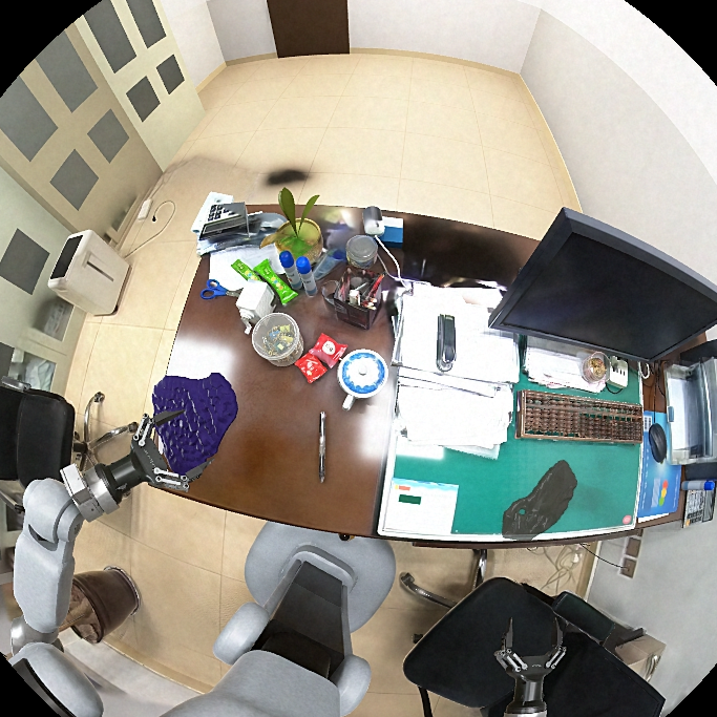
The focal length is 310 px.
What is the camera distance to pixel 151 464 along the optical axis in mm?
395

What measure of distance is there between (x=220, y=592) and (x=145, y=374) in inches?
48.13

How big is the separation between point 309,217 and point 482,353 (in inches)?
22.26

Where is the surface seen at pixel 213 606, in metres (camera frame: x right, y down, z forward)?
(-0.743, 1.235, 1.116)

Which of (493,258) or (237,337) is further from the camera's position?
(493,258)

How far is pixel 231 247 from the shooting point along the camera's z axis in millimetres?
770

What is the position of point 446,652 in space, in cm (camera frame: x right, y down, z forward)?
(27.4, 91.1, 64.5)

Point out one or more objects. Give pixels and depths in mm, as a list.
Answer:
- desk calculator [224,224]: 715 mm
- black monitor [611,300]: 404 mm
- office chair [47,413]: 891 mm
- printer [716,396]: 452 mm

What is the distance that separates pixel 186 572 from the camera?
1.166 metres

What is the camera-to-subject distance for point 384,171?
1.816 metres

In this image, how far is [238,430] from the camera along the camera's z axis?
63.7 centimetres

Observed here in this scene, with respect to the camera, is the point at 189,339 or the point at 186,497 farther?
the point at 189,339

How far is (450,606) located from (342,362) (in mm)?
1201

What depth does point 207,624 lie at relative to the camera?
1081 mm

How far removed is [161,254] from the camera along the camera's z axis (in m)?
1.700

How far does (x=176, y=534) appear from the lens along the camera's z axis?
122.4 centimetres

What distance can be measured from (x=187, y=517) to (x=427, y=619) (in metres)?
1.272

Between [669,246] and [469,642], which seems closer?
[469,642]
